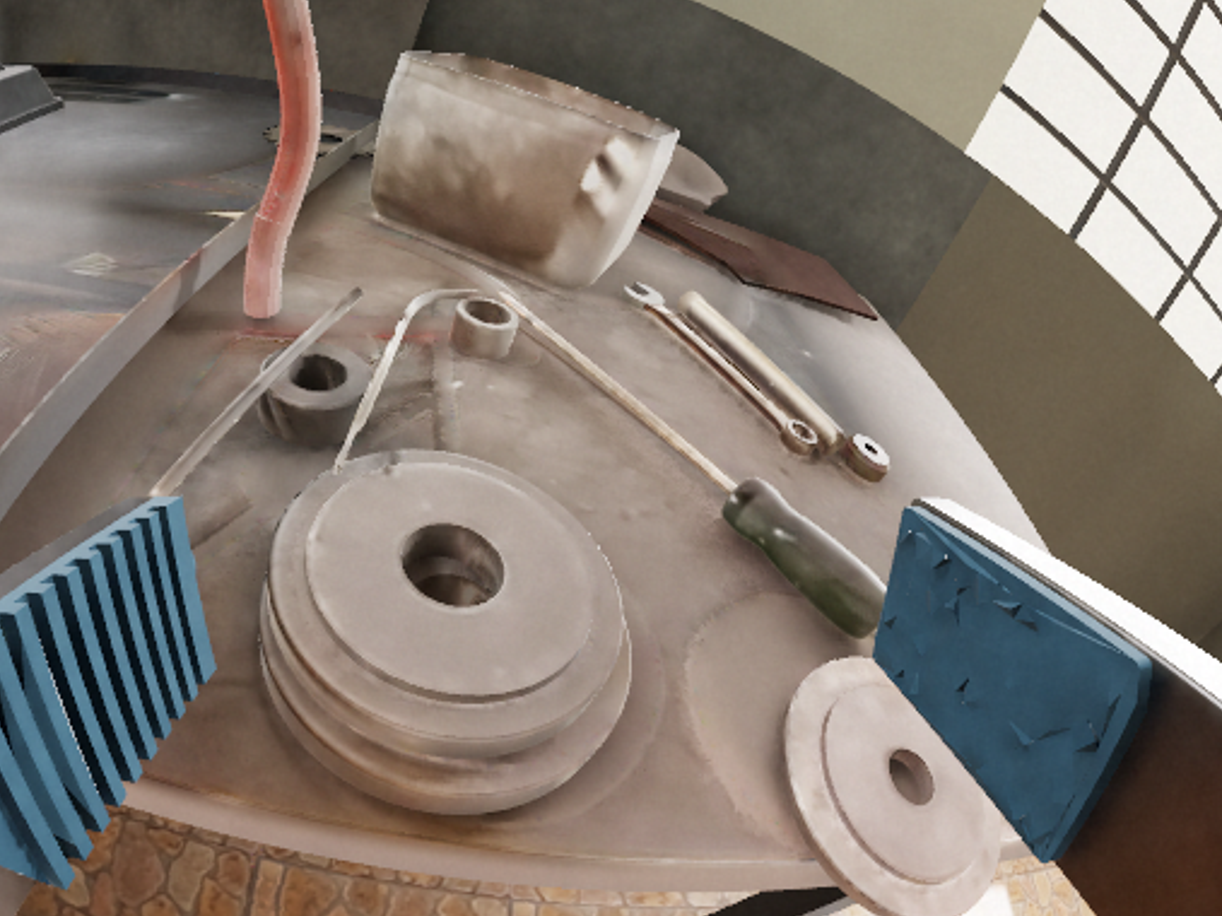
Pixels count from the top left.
Query: Before the grasp: does the grey flange at 466,514 fit within a 40 mm grip aperture?
Result: no
Query: I need to know which is nearer the camera, the square bin or the grey flange at 466,514.
Result: the grey flange
Query: the depth at the thin rod at 208,442?
Result: ~173 mm
